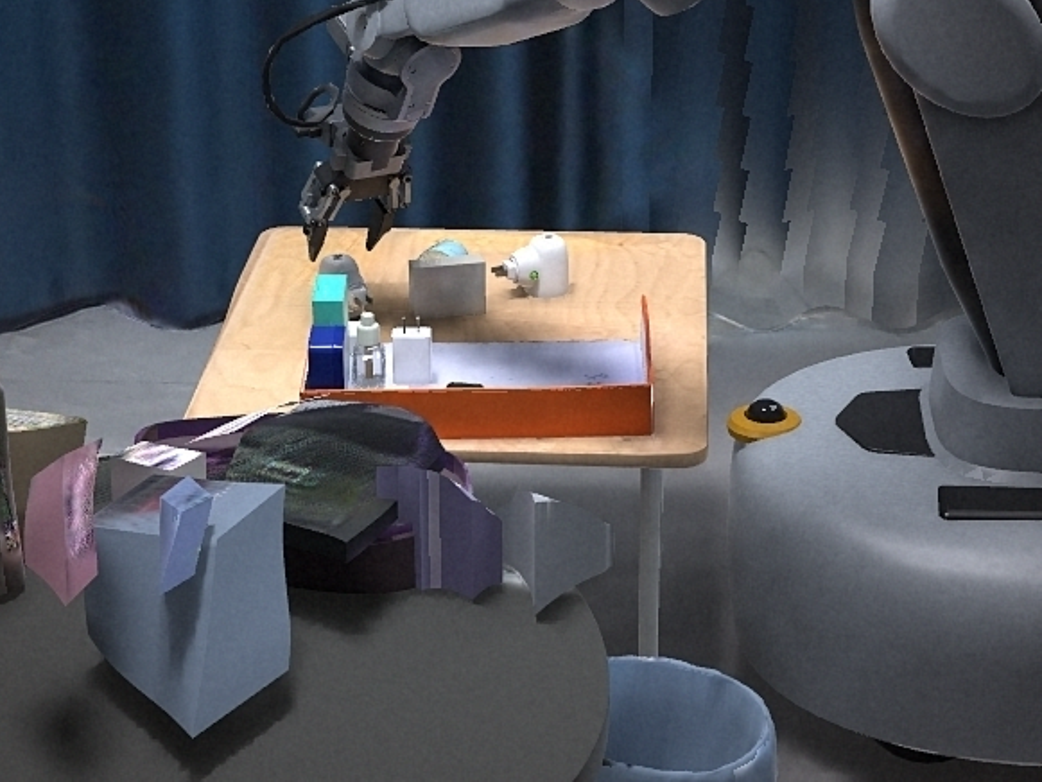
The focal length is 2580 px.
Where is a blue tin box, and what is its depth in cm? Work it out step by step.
Position in the image: (336, 363)
Endpoints: (328, 326), (328, 389)
Size in the image = 389 - 326 = 63 px
Actual size ≈ 5.7 cm
Depth = focal length · actual size / size in the image = 2580 · 5.7 / 63 = 233.4 cm
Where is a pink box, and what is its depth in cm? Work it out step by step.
Position in the image: (72, 535)
Endpoints: (58, 595), (64, 455)
Size in the image = √((64 - 58)² + (595 - 455)²) = 140 px
Actual size ≈ 8.9 cm
Depth = focal length · actual size / size in the image = 2580 · 8.9 / 140 = 164.0 cm
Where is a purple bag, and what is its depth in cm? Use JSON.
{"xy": [447, 530], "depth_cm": 183.4}
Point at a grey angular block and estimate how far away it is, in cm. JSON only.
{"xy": [562, 530], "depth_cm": 182.5}
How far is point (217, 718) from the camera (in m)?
1.64
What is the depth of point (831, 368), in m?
2.60
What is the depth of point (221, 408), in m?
2.31
